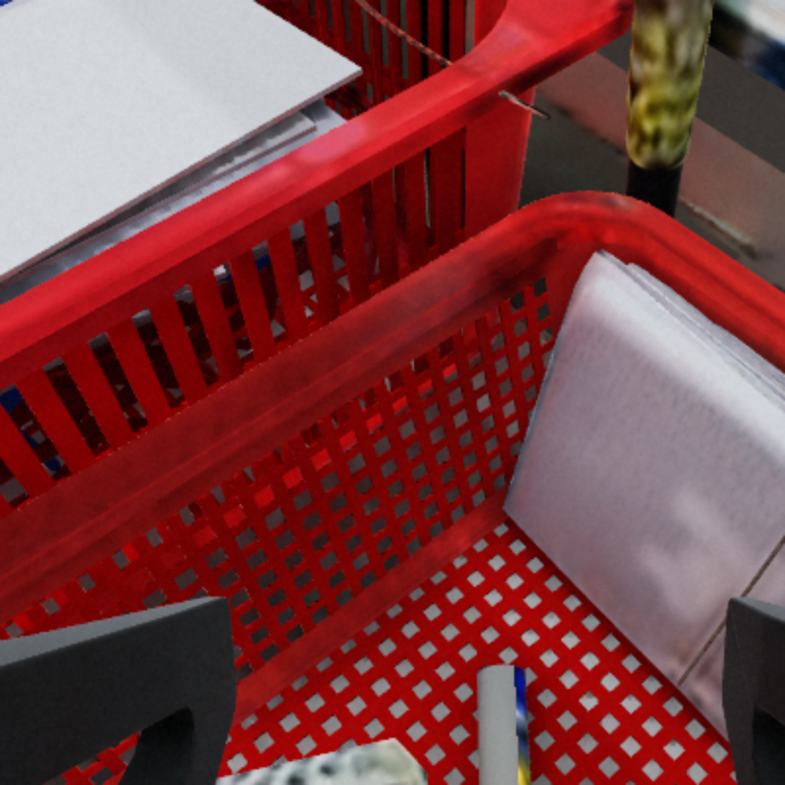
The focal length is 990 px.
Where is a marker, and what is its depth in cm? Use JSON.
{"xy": [493, 738], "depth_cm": 24.7}
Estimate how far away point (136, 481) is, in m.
0.21
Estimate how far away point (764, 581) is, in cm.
23.8
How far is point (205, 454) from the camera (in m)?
0.21
